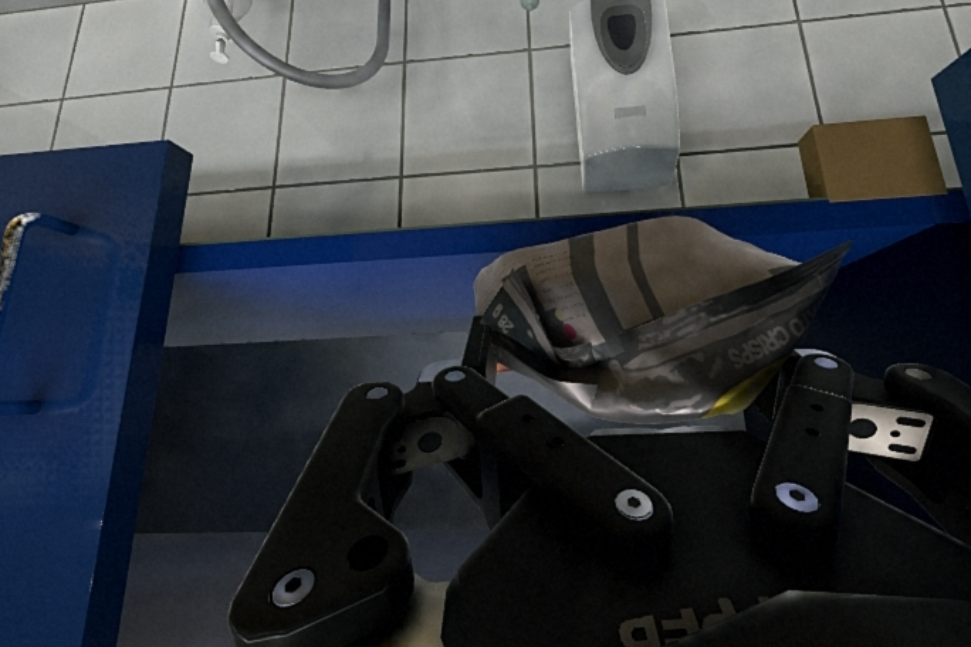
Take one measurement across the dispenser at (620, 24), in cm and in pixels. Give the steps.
Actual size ≈ 7.7 cm
Edges: (592, 26), (652, 22)
Apparent size = √((652 - 592)² + (26 - 22)²) = 60 px
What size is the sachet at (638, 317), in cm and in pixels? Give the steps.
Actual size ≈ 9.9 cm
Edges: (474, 296), (801, 339)
Apparent size = √((801 - 474)² + (339 - 296)²) = 330 px
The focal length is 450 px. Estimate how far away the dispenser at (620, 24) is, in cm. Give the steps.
Distance = focal length × actual size / apparent size = 450 × 7.7 / 60 = 57.8 cm
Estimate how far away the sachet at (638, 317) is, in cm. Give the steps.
Distance = focal length × actual size / apparent size = 450 × 9.9 / 330 = 13.5 cm
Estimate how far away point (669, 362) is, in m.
0.126
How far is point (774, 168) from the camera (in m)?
0.618
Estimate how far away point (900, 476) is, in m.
0.108
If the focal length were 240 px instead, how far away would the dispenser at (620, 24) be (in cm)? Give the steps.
Distance = focal length × actual size / apparent size = 240 × 7.7 / 60 = 30.8 cm
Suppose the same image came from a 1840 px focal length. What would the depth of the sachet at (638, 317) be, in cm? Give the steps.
Distance = focal length × actual size / apparent size = 1840 × 9.9 / 330 = 55.2 cm
